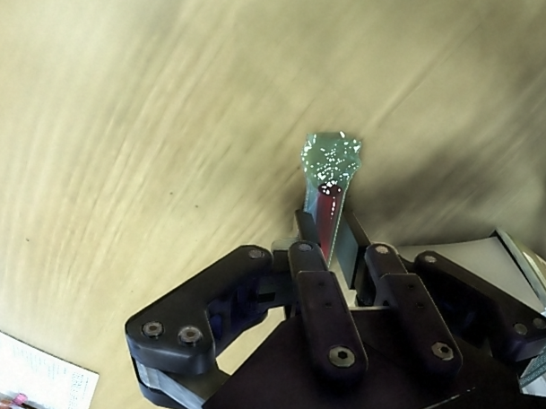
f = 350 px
Test item: indicate whether the printed sheet at (x=55, y=384) is located left or right of the gripper. Reply in plain English.
Going by the photo, left.
State whether point (x=13, y=361) appears left or right of the gripper. Reply in plain English.
Left for point (x=13, y=361).
Can you confirm point (x=50, y=375) lies to the right of the end effector?
no
